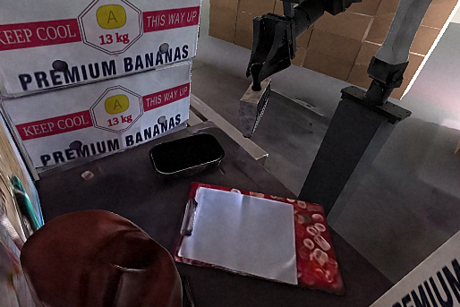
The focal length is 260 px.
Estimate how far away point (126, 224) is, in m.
0.419
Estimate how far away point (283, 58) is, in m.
0.547
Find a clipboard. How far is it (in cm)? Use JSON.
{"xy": [241, 221], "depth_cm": 62.5}
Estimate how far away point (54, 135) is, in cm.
68.6
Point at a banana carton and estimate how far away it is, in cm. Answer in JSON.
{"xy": [132, 5], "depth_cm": 61.5}
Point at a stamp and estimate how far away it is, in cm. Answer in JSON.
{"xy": [252, 114], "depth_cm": 57.6}
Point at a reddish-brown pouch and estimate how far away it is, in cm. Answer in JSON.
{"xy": [79, 259], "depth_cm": 35.5}
